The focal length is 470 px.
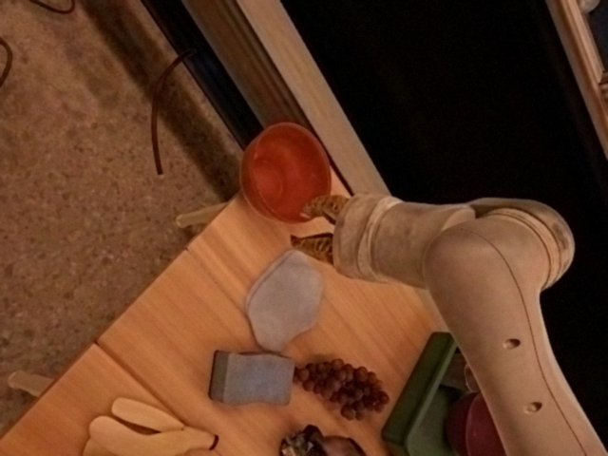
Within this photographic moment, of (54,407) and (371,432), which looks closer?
(54,407)

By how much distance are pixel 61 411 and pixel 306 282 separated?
0.371 meters

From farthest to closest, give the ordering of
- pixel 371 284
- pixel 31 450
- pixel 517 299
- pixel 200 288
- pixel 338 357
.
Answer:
pixel 371 284 → pixel 338 357 → pixel 200 288 → pixel 31 450 → pixel 517 299

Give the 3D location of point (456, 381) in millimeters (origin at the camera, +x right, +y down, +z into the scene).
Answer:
(284, 286, 881)

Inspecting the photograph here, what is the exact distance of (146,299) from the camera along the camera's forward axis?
58.5 cm

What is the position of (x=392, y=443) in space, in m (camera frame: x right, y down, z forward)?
(0.149, 0.362, 0.795)

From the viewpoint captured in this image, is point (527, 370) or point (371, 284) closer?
point (527, 370)

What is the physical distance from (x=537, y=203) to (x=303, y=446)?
468mm

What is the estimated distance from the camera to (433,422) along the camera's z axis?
912 mm

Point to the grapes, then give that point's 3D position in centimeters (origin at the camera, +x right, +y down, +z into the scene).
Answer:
(360, 407), at (8.8, 28.0, 73.8)

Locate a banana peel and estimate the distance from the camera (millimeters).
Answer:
(171, 442), 554 millimeters

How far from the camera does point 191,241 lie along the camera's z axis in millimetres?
638

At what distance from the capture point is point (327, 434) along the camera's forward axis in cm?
74.4

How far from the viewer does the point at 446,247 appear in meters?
0.351

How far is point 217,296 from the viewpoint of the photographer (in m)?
0.648

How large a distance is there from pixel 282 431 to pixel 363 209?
0.390 meters

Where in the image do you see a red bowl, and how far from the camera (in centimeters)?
[281, 175], 73.4 centimeters

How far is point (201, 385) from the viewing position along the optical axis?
0.619 metres

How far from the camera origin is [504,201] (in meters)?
0.406

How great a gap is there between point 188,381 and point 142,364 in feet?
0.218

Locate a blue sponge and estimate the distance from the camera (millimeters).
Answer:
(228,372), 601 millimeters
